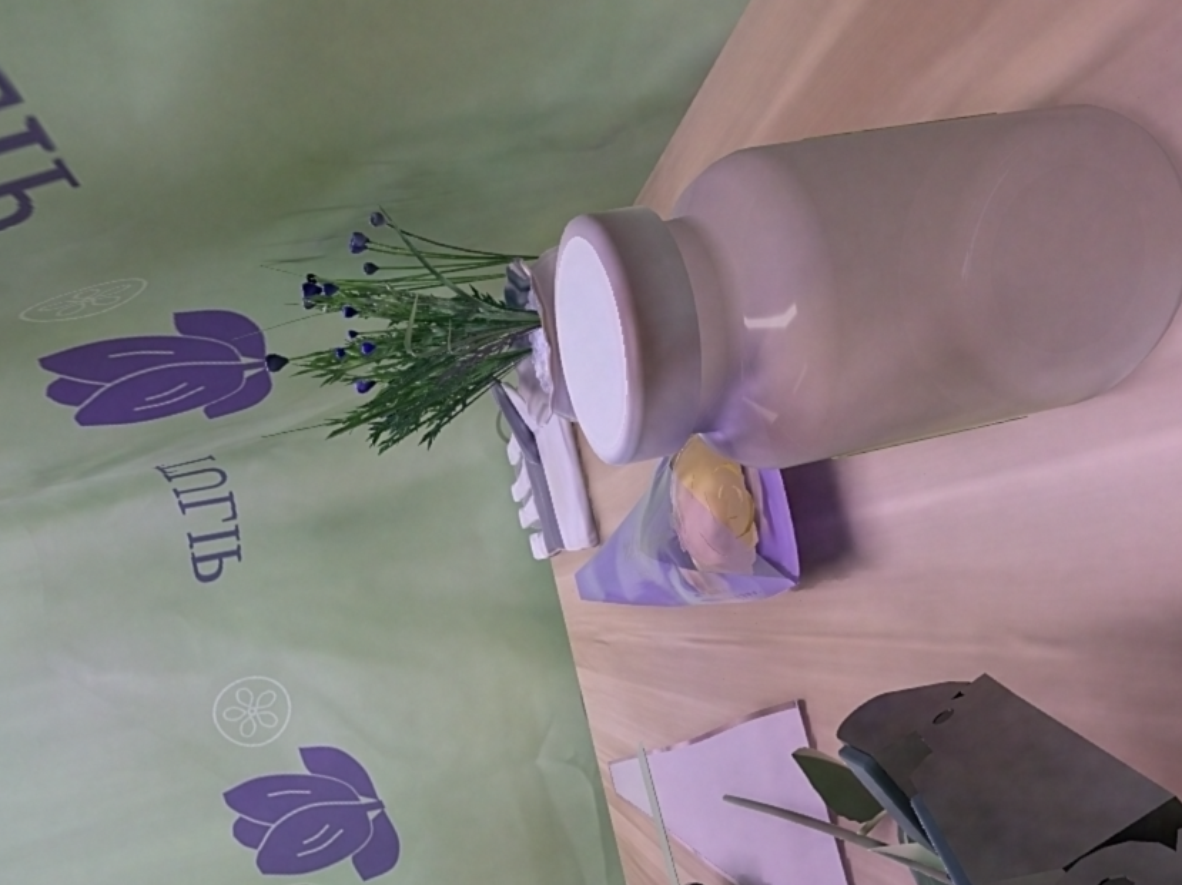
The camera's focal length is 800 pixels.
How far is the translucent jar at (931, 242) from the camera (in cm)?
15.6
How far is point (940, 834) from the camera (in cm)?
11.0
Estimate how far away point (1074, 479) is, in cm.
19.5
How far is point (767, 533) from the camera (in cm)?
34.2
